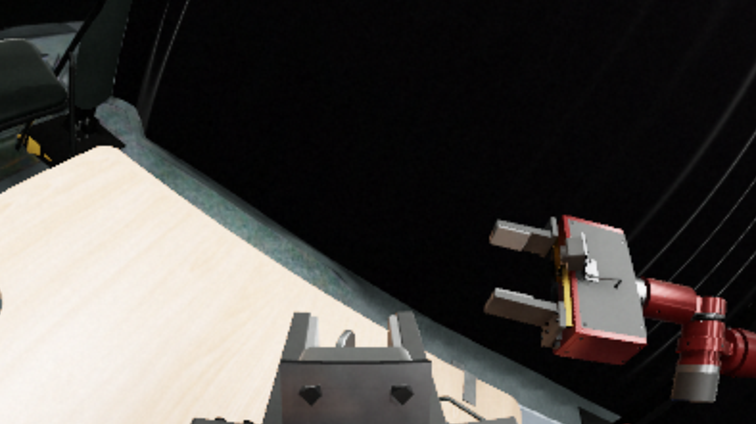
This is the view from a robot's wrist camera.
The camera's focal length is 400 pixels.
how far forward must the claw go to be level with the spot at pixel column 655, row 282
151 mm
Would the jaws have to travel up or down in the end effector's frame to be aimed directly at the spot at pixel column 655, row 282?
down
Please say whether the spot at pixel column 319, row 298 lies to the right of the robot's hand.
no
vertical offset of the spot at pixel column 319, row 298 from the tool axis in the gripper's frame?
125 mm down
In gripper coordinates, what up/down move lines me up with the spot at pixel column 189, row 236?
53 mm down
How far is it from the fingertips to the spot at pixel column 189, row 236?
279 mm
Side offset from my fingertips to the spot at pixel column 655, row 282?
318 mm right
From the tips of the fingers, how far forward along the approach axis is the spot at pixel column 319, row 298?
227 mm
